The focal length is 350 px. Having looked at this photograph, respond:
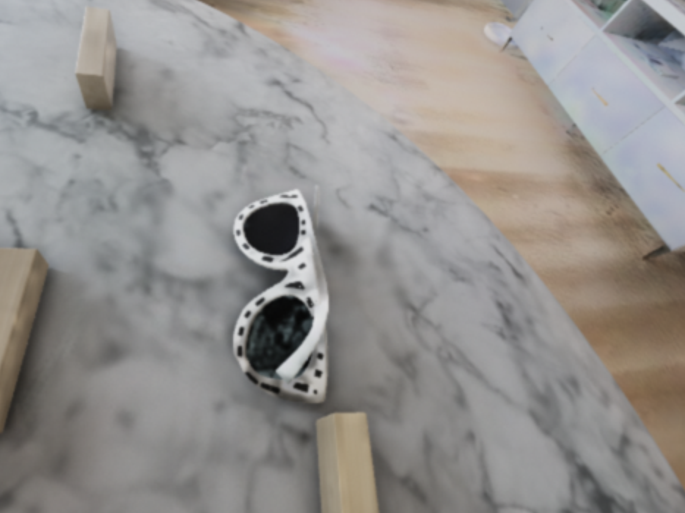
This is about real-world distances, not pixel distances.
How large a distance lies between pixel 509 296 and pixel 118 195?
25.4 centimetres

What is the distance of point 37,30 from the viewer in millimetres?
222

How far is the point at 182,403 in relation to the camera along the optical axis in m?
0.146

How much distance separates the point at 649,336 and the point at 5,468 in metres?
1.842

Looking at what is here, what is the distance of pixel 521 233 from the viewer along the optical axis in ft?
5.016

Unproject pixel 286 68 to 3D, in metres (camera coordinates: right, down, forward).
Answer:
(-0.052, -0.166, 0.299)

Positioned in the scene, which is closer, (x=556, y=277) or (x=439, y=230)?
(x=439, y=230)

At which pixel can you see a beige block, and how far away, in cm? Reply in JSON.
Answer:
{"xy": [90, 62], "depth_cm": 19.1}

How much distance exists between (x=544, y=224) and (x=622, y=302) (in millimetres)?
396

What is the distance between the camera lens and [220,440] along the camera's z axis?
0.477 feet

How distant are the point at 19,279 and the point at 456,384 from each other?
0.219 metres

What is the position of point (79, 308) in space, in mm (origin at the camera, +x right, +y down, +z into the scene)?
(-125, 24, 148)

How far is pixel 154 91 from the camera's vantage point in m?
0.232

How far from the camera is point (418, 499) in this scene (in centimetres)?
16.5

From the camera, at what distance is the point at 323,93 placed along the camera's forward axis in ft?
0.978

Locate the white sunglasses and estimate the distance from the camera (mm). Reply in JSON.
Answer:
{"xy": [283, 346], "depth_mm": 165}

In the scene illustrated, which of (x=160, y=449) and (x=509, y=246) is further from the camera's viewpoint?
(x=509, y=246)

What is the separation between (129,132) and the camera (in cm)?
20.7

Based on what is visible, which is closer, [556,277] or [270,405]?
[270,405]

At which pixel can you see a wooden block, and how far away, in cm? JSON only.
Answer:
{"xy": [6, 302], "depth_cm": 12.5}
